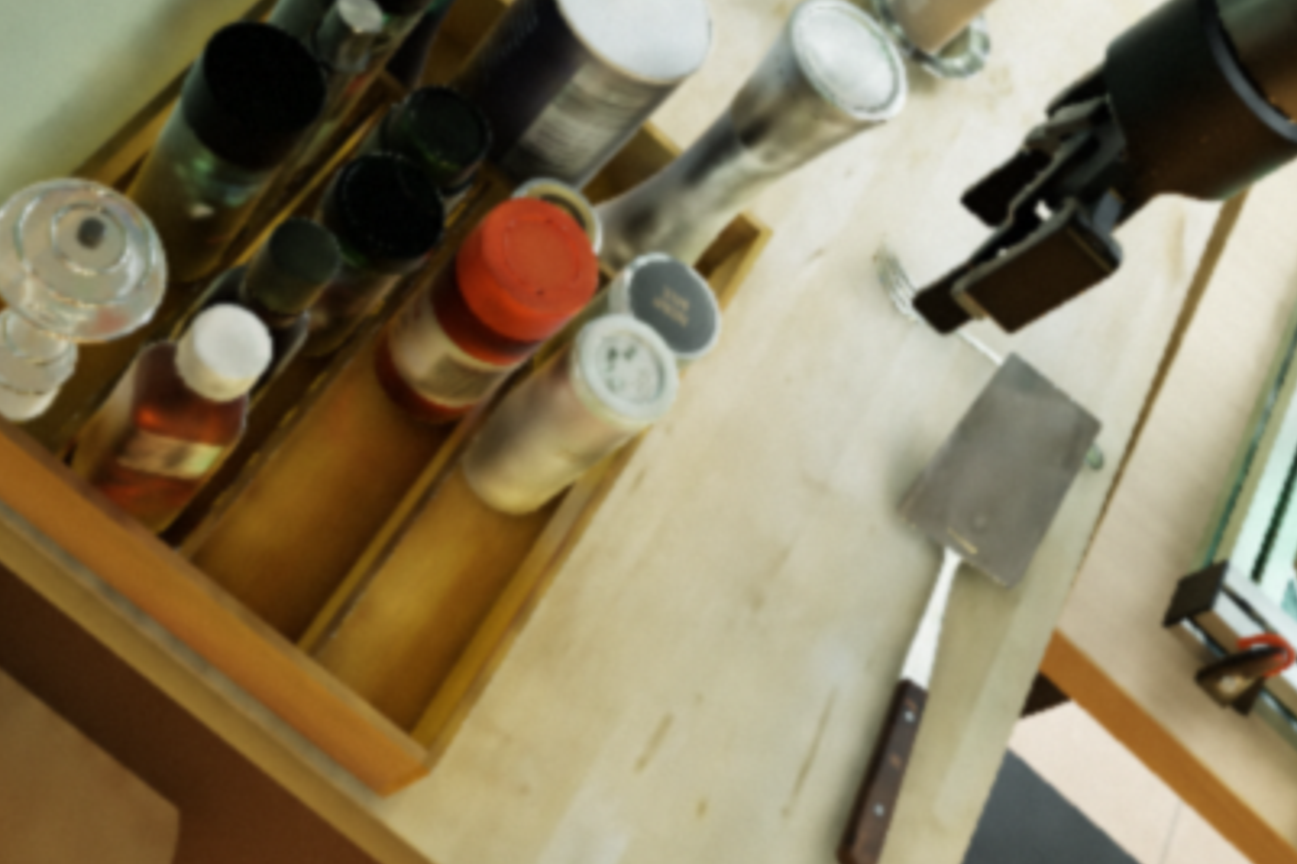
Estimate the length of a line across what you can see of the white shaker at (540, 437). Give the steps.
Real size ≈ 4.6 cm
Opposite edges: (507, 397), (573, 478)
Size in pixels = √((573 - 507)² + (478 - 397)²) = 104 px
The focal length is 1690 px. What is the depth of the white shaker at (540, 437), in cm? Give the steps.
Depth = focal length · real size / size in pixels = 1690 · 4.6 / 104 = 74.7 cm
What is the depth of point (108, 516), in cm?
64.4
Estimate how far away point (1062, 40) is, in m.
1.168
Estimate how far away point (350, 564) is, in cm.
73.6
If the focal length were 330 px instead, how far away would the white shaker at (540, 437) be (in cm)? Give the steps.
Depth = focal length · real size / size in pixels = 330 · 4.6 / 104 = 14.6 cm
